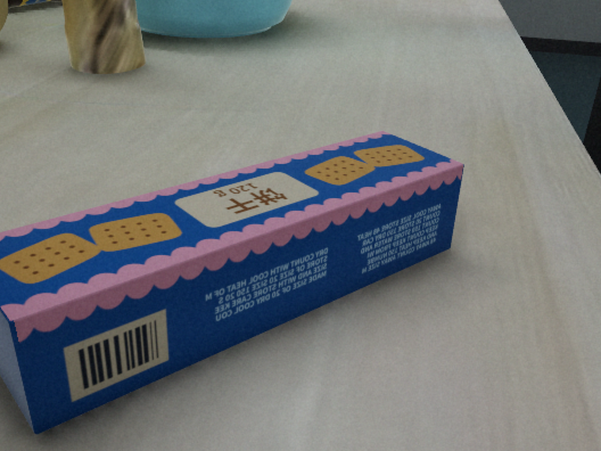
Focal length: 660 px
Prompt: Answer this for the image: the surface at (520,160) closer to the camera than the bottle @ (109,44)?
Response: Yes

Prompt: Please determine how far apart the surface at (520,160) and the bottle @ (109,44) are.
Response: The distance is about 0.355 m.

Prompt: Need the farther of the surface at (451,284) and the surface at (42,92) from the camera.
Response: That would be the surface at (42,92).

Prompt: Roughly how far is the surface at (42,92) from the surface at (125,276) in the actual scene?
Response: roughly 0.373 m

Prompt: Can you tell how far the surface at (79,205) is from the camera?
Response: Roughly 0.360 m.

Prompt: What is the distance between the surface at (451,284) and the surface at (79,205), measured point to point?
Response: Close to 0.201 m.

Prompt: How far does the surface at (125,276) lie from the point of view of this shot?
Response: About 0.214 m.

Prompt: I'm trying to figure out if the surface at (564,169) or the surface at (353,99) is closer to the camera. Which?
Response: The surface at (564,169) is closest.

